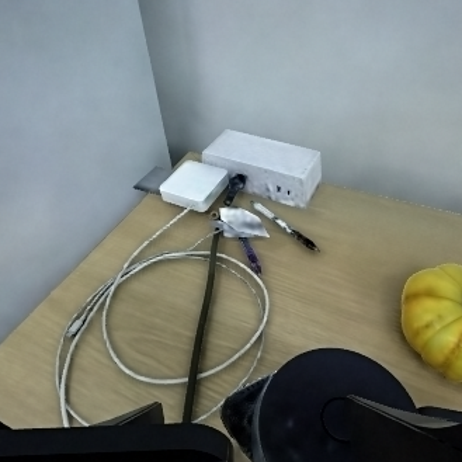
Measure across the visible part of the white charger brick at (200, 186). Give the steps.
Actual size ~ 8.5 cm
Opposite edges: (168, 177), (220, 192)
Size in pixels = sqrt((220 - 168)**2 + (192 - 177)**2) = 54 px
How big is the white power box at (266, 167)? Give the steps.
Actual size ~ 19.2 cm
Opposite edges: (205, 150), (321, 183)
Size in pixels = sqrt((321 - 205)**2 + (183 - 150)**2) = 121 px
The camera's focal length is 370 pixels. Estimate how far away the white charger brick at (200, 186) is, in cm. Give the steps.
Depth = focal length * actual size / size in pixels = 370 * 8.5 / 54 = 58.2 cm
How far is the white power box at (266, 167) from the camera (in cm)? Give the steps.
Depth = focal length * actual size / size in pixels = 370 * 19.2 / 121 = 58.7 cm
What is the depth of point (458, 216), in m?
0.552
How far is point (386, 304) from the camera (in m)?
0.442
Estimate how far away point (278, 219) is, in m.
0.534
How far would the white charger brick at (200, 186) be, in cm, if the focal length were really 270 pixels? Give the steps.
Depth = focal length * actual size / size in pixels = 270 * 8.5 / 54 = 42.5 cm
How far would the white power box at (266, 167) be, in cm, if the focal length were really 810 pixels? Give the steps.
Depth = focal length * actual size / size in pixels = 810 * 19.2 / 121 = 128.5 cm
